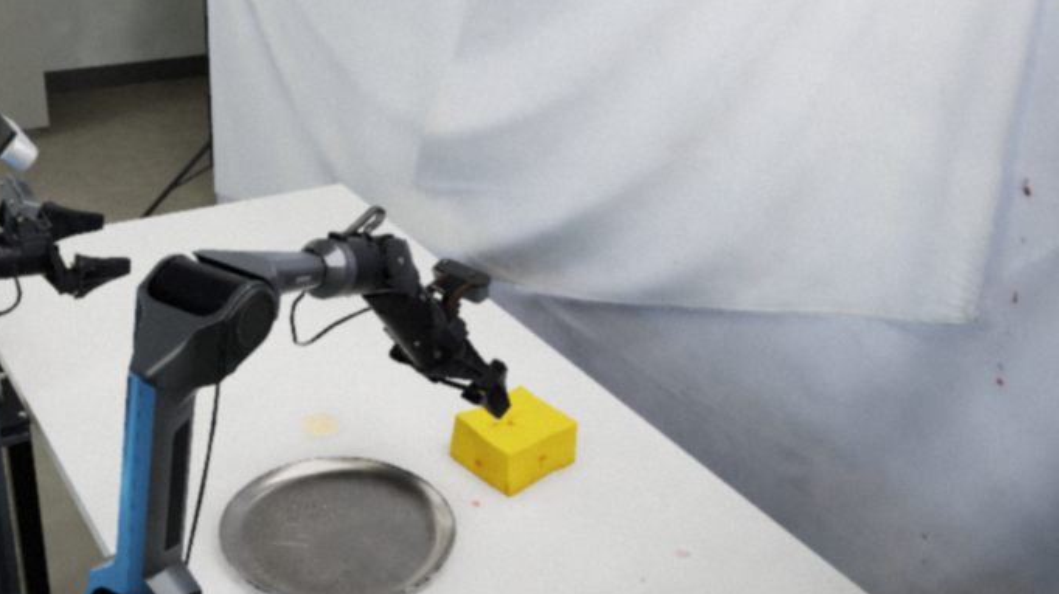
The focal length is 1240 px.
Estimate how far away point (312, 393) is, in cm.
166.4
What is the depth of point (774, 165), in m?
1.726
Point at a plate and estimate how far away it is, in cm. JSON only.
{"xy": [309, 506], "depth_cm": 144.4}
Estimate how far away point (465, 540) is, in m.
1.408
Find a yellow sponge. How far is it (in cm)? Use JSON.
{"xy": [514, 458], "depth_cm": 146.8}
